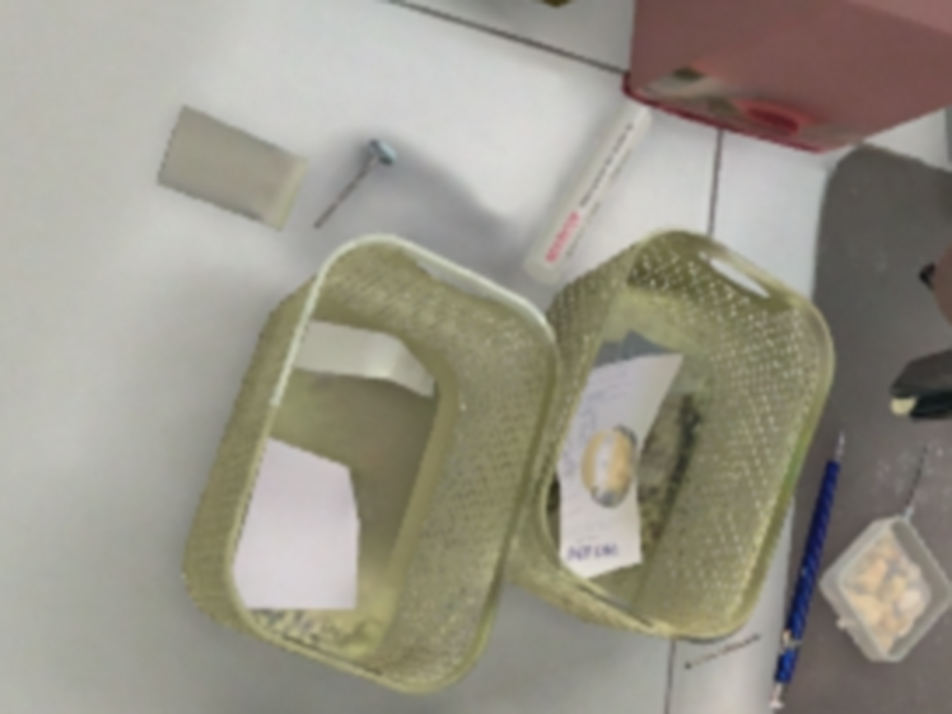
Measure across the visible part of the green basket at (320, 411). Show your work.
Physical span ≈ 12.9 cm
Opposite edges: (234, 407), (528, 509)
Span in the image = √((528 − 234)² + (509 − 407)²) = 311 px
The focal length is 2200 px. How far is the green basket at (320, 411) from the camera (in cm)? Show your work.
Depth = focal length × physical span / span in the image = 2200 × 12.9 / 311 = 91.3 cm
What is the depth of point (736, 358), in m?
1.057
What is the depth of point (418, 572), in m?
0.961
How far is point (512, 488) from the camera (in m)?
0.932
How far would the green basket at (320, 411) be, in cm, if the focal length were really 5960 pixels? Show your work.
Depth = focal length × physical span / span in the image = 5960 × 12.9 / 311 = 247.2 cm
